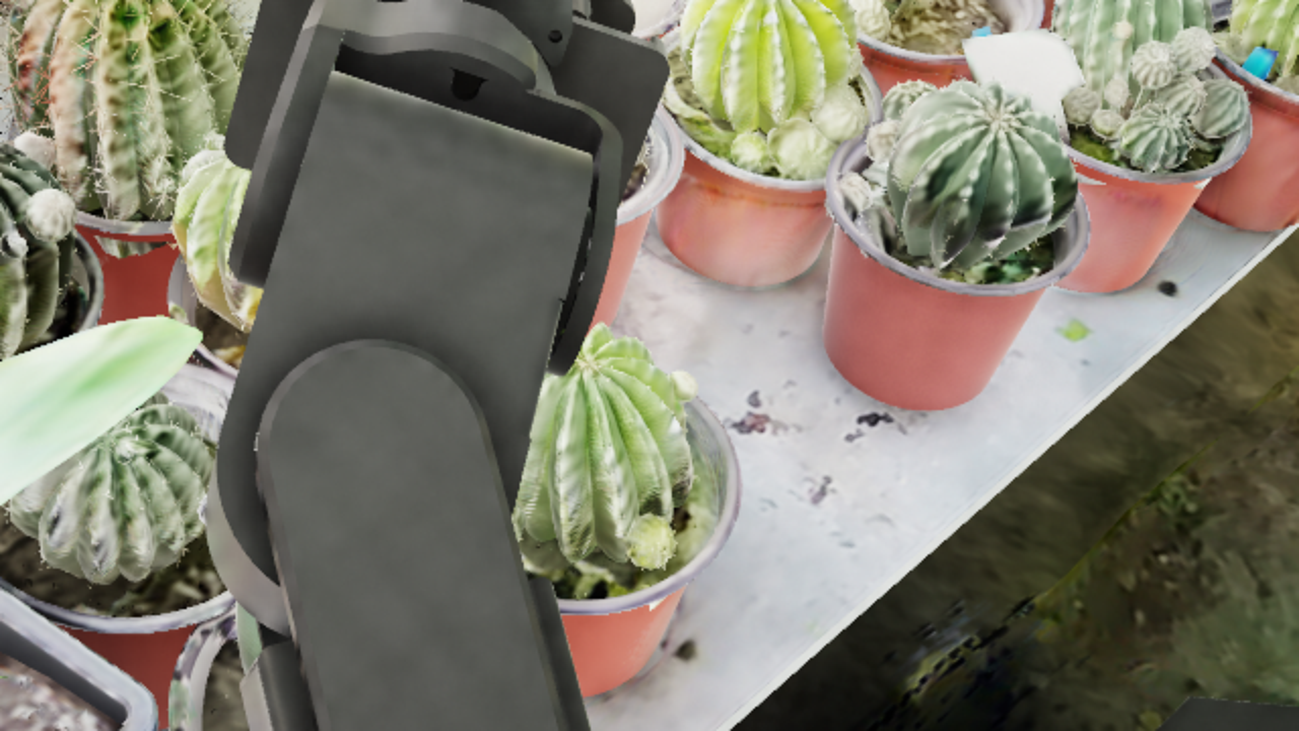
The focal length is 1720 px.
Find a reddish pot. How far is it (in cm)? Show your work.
Position in the image: (910, 317)
Edge pixels: (832, 240), (1087, 245)
Apparent size = sqrt((1087 - 832)**2 + (245 - 240)**2) = 255 px
Real size ~ 10.9 cm
Depth = focal length * real size / apparent size = 1720 * 10.9 / 255 = 73.5 cm
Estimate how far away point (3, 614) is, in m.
0.530
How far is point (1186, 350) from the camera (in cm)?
152.8
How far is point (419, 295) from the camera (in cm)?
33.6
